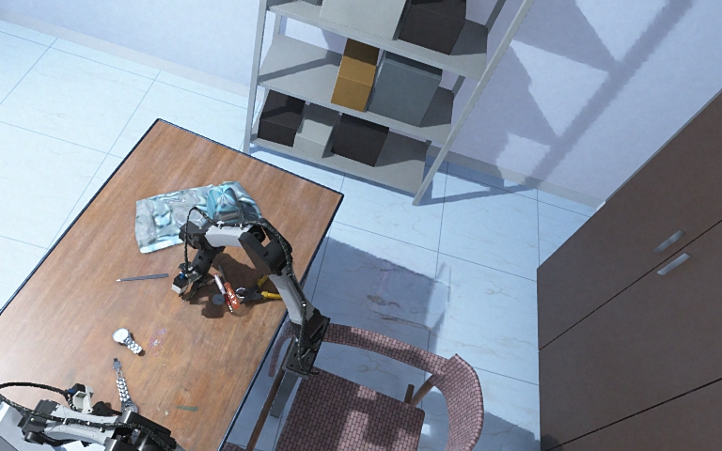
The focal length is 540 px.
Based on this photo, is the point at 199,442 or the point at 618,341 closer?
the point at 199,442

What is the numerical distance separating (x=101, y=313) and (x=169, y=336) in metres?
0.208

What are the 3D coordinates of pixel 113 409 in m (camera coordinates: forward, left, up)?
(1.448, 0.661, -0.490)

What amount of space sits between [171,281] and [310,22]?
1.266 m

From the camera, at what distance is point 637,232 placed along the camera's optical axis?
7.276 ft

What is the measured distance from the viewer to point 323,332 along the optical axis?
170.1 centimetres

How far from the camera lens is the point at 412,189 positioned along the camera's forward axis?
10.000ft

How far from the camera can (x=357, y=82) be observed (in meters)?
2.532

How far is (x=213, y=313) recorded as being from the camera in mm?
1664

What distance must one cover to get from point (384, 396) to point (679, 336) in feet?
3.422

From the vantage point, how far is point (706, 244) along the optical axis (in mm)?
1825

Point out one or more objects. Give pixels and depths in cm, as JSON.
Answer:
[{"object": "yellow handled pliers", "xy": [254, 296], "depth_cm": 170.6}]

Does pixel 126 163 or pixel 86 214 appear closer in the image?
pixel 86 214

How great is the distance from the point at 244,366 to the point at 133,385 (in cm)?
30.2

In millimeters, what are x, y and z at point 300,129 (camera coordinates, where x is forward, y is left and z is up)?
(2936, 328, 521)

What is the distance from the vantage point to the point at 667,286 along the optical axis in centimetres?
195.0

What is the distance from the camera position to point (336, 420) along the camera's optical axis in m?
1.965

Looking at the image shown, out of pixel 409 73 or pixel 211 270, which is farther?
pixel 409 73
